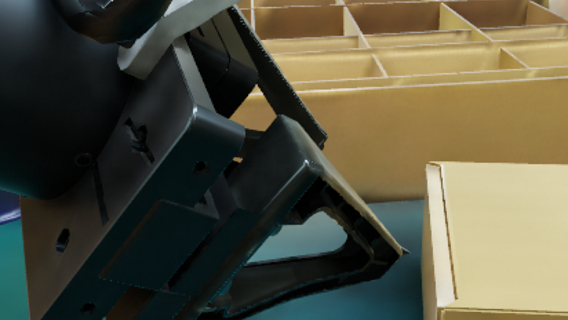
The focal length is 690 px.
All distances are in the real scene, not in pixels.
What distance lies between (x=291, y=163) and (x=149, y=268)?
3.8cm

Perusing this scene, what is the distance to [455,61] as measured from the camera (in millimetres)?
447

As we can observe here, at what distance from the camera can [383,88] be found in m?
0.355

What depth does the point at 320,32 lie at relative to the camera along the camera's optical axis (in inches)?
22.68

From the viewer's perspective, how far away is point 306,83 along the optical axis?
376mm

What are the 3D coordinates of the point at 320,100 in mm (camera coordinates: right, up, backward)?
(19, 31, -355)

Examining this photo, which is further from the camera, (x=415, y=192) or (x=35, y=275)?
(x=415, y=192)

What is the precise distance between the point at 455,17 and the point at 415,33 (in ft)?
0.196

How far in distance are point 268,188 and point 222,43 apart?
3.9 centimetres

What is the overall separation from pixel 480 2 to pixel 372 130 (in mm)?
273

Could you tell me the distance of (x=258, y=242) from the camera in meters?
0.157

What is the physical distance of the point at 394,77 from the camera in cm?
37.9

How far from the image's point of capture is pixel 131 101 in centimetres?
15.1

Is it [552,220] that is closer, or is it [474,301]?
[474,301]

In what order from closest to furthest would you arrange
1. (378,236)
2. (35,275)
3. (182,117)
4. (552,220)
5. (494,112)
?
(182,117), (35,275), (378,236), (552,220), (494,112)

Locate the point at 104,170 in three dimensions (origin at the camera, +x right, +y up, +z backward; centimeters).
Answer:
(-3.8, -0.2, -15.0)

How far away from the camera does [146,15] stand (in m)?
0.124

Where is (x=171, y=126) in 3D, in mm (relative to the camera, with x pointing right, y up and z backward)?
(-21, 6, -135)

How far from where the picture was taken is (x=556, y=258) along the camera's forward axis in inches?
8.93

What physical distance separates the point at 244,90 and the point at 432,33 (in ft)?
1.178

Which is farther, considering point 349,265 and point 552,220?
point 552,220

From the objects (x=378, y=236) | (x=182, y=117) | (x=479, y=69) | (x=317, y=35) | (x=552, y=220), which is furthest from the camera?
(x=317, y=35)
